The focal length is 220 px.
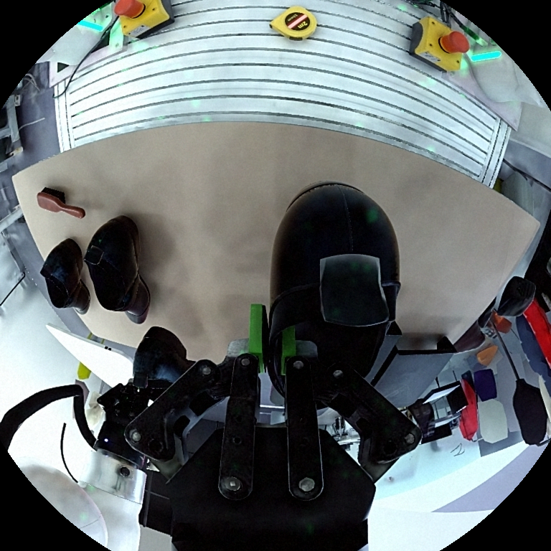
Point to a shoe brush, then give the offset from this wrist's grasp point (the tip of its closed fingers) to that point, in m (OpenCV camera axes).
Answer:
(47, 198), offset (-0.405, -0.164, 0.083)

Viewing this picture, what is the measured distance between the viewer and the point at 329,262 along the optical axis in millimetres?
73

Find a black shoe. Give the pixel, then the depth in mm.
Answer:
(123, 289), 285 mm

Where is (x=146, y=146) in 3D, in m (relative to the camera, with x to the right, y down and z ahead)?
(-0.169, -0.169, 0.221)

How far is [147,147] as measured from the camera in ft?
0.727

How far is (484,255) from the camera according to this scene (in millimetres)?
295

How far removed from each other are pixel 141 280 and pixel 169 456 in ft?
1.241

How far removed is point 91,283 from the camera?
403 mm

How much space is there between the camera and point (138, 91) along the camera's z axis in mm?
251

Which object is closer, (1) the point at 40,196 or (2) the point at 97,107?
(1) the point at 40,196

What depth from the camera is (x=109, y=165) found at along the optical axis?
0.761 ft

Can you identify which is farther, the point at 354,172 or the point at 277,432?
the point at 354,172

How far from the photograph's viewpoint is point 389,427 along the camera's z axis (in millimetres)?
68

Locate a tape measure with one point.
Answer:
[295,26]

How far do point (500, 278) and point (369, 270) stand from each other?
0.562 meters

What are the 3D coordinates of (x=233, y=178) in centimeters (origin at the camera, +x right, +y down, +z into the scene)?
(-5.2, -12.1, 25.5)

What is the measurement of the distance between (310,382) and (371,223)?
0.073 m

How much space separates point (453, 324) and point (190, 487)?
63.4 cm

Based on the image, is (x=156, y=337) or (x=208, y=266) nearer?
(x=156, y=337)

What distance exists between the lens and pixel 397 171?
9.10 inches
